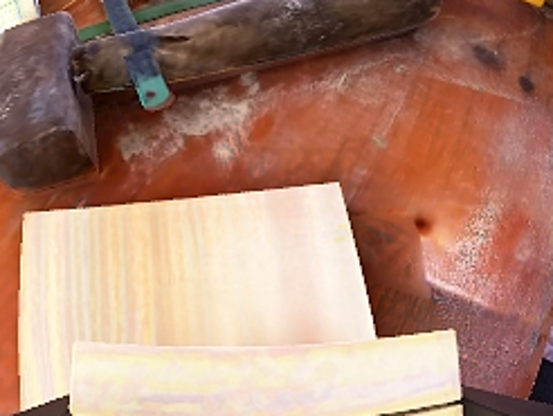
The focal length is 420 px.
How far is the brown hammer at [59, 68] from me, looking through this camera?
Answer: 161 millimeters
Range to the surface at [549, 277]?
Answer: 187 millimeters
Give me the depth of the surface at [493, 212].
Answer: 200 millimeters
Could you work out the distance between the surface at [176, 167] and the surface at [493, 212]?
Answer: 161 millimeters
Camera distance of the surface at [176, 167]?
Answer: 194 millimeters
